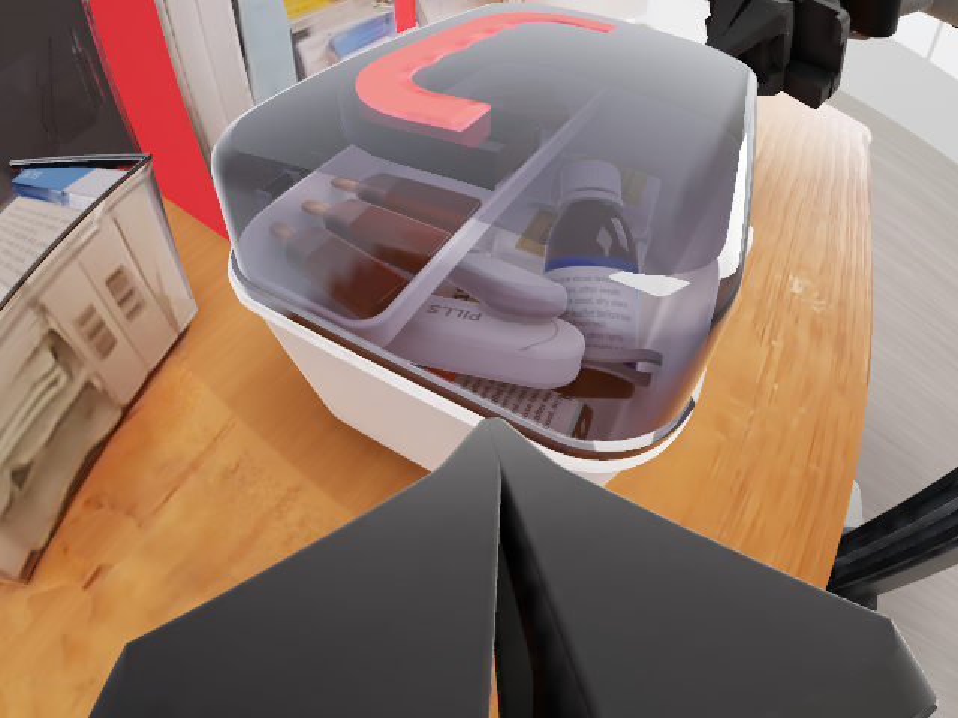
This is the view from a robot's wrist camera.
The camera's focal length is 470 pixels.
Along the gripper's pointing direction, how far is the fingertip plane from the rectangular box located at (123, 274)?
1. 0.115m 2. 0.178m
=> 1.
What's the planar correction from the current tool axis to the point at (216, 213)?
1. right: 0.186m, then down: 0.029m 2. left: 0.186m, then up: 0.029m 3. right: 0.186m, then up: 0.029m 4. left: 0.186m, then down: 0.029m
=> 2.
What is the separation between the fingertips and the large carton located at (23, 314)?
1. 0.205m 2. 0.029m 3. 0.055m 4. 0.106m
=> 1.
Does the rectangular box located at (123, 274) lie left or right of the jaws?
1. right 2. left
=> 2.
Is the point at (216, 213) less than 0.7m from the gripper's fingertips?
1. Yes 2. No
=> 1.
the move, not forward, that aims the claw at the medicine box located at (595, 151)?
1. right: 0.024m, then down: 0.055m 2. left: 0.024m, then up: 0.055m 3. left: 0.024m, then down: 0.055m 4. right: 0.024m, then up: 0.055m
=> 4.
